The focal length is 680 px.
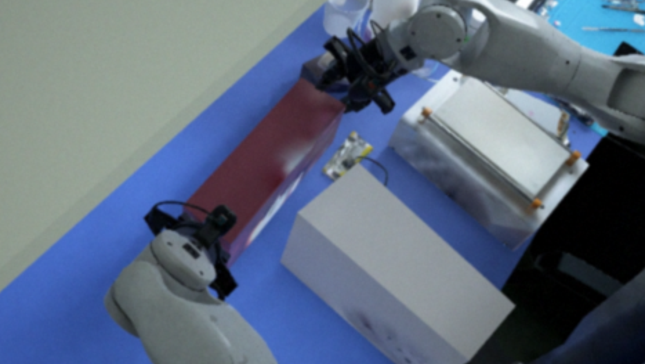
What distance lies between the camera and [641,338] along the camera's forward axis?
659mm

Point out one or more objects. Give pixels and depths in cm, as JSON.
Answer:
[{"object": "white heated separation platform", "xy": [460, 141], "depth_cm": 111.4}, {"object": "white box", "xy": [370, 253], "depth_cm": 91.4}]

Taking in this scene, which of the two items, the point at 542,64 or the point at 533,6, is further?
the point at 533,6

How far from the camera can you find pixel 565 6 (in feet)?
4.843

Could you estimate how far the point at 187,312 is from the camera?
646 mm

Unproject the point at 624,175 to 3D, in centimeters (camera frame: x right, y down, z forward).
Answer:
(76.2, -1.7, 173.2)

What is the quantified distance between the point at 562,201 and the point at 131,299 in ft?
4.126

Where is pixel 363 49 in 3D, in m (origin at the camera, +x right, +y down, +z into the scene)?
(0.062, -0.197, 1.018)

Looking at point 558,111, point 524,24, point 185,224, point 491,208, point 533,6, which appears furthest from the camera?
point 533,6

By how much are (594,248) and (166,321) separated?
1242mm

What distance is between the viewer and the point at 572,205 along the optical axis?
1656 mm

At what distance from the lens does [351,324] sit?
3.430ft

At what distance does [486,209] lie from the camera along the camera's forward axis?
113.2 cm

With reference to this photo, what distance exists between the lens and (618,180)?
1.719 m

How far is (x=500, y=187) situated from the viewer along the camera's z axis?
1.110 metres

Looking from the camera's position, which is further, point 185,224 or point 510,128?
point 510,128

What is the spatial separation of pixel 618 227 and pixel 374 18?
0.910 metres

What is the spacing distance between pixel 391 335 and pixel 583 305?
1.054 m
